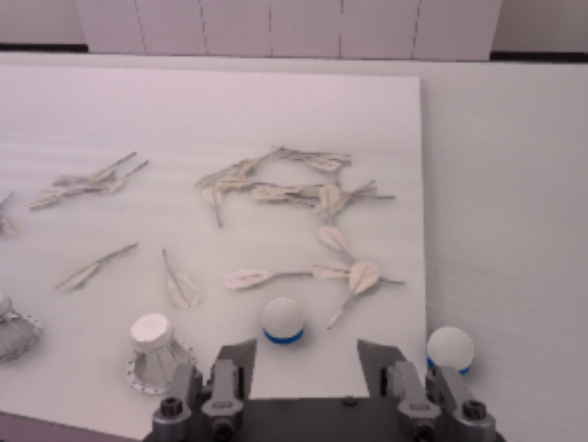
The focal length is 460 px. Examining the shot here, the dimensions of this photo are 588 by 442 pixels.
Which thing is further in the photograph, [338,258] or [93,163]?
[93,163]

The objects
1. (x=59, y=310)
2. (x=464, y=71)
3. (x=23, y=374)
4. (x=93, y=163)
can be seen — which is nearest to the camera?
(x=23, y=374)

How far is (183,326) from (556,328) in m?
0.246

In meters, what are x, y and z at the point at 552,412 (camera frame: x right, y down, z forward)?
(0.143, 0.106, 0.253)

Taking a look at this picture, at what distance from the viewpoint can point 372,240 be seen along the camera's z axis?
0.378 meters

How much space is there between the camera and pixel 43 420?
0.250 metres

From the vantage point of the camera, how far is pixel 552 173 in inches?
18.29

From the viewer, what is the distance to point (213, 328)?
0.993 feet

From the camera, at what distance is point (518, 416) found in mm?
252

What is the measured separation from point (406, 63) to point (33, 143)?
0.559 meters

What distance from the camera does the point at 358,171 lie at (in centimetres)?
47.0

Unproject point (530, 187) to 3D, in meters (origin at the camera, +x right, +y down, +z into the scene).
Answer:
(0.223, -0.030, 0.444)

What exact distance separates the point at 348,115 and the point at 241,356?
1.489ft

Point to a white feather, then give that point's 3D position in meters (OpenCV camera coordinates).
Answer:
[243,278], at (-0.038, 0.043, 0.340)

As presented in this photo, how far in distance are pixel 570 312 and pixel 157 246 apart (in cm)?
31.0

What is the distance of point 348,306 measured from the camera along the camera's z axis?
12.48 inches

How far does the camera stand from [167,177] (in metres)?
0.470

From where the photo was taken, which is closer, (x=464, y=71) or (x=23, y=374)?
(x=23, y=374)
